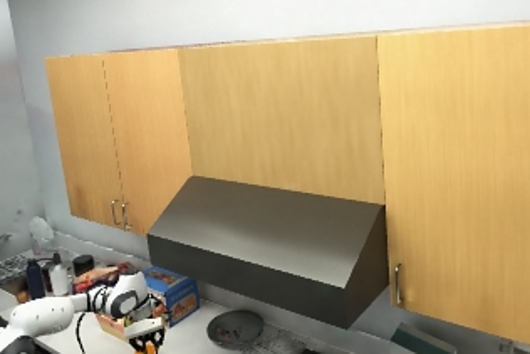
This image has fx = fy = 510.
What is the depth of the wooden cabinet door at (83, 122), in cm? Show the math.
Actual size ~ 76.8 cm
Edge pixels: (72, 55), (101, 224)
Size in the image = sqrt((101 - 72)**2 + (224 - 55)**2) = 171 px
Depth = focal length * actual size / size in the image = 510 * 76.8 / 171 = 229.1 cm
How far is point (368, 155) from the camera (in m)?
1.392
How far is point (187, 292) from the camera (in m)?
2.389
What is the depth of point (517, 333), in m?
1.237
